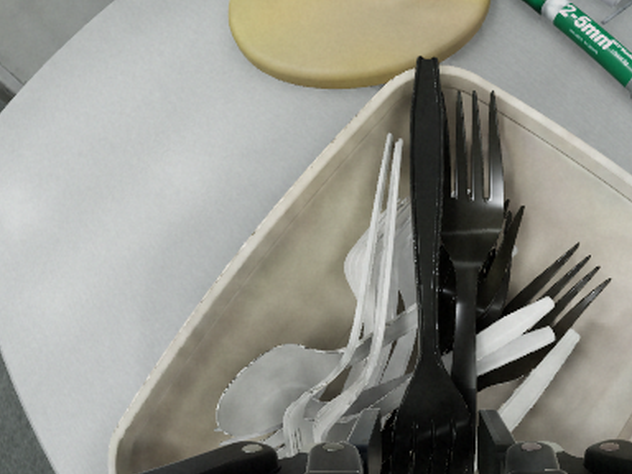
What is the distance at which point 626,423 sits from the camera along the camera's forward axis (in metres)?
0.11

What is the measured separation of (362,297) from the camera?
152 millimetres

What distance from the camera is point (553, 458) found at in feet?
0.25

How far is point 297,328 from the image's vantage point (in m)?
0.18

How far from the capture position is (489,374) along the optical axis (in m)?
0.15

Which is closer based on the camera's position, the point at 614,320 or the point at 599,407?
the point at 599,407

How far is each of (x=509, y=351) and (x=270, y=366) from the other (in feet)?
0.30

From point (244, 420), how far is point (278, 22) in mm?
207

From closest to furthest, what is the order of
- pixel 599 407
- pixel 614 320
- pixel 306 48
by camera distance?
1. pixel 599 407
2. pixel 614 320
3. pixel 306 48

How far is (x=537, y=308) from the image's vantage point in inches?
5.77

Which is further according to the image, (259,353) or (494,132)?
(259,353)

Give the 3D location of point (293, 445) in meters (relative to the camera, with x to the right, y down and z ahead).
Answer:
(-0.011, 0.073, 0.144)

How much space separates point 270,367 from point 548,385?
11.5cm

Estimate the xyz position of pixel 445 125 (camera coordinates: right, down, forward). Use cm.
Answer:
(4.8, -4.3, 15.9)

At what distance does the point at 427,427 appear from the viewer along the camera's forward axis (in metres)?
0.13

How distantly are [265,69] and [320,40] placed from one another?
0.112 ft

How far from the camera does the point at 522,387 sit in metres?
0.15
